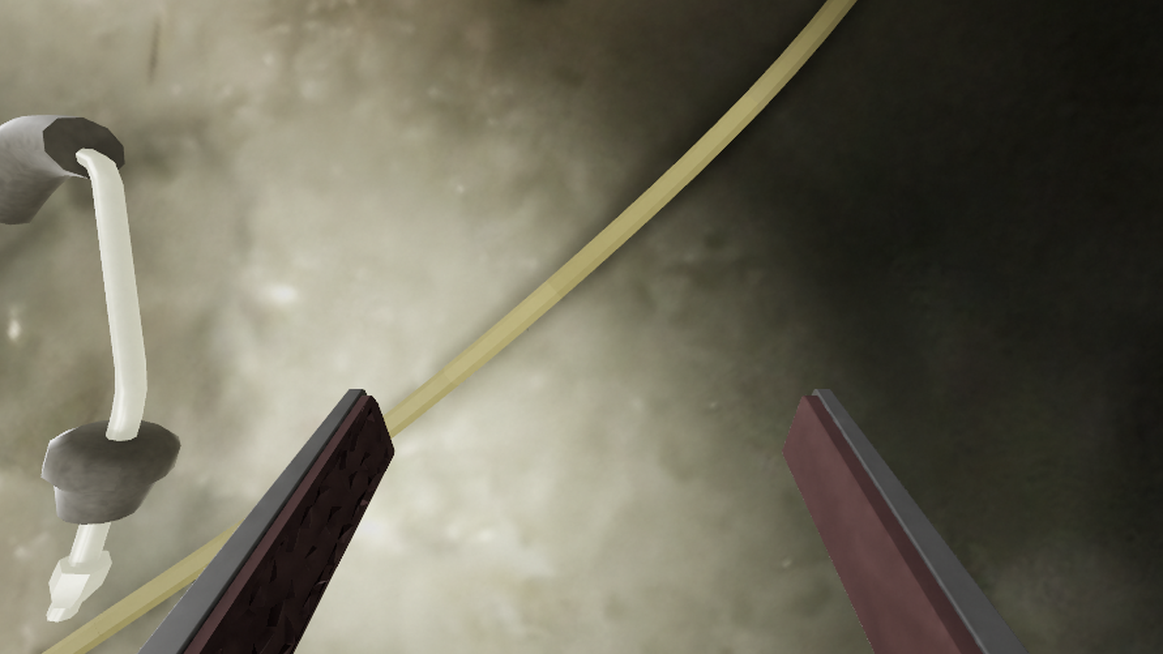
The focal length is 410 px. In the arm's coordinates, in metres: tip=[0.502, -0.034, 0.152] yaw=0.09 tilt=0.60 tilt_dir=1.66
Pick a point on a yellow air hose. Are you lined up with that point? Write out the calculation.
Yellow air hose: pixel (651, 206)
Spot straight below the gripper: (594, 376)
Gap right in the image ≈ 0.027 m
Gap up in the image ≈ 0.079 m
Image right, in the arm's axes = (cos(yaw), sin(yaw)) = (cos(0.09), sin(0.09)) = (0.996, 0.090)
Image up, in the arm's axes = (-sin(yaw), cos(yaw)) = (-0.090, 0.996)
Move = gap right × image right + gap up × image up = 0.027 × (0.996, 0.090) + 0.079 × (-0.090, 0.996) = (0.020, 0.081) m
Target = tip + move = (0.502, -0.034) + (0.020, 0.081) = (0.522, 0.047) m
Length of the move = √(0.020² + 0.081²) = 0.083 m
Lined up (within 0.02 m)? 0.083 ≥ 0.02, so no
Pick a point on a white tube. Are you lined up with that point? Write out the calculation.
White tube: pixel (120, 464)
Spot straight below the gripper: (594, 376)
Gap right in the image ≈ -0.174 m
Gap up in the image ≈ -0.027 m
Image right, in the arm's axes = (cos(yaw), sin(yaw)) = (cos(0.09), sin(0.09)) = (0.996, 0.090)
Image up, in the arm's axes = (-sin(yaw), cos(yaw)) = (-0.090, 0.996)
Move = gap right × image right + gap up × image up = -0.174 × (0.996, 0.090) + (-0.027) × (-0.090, 0.996) = (-0.171, -0.043) m
Target = tip + move = (0.502, -0.034) + (-0.171, -0.043) = (0.331, -0.077) m
Length of the move = √((-0.171)² + (-0.043)²) = 0.176 m
Lined up (within 0.02 m)? 0.176 ≥ 0.02, so no
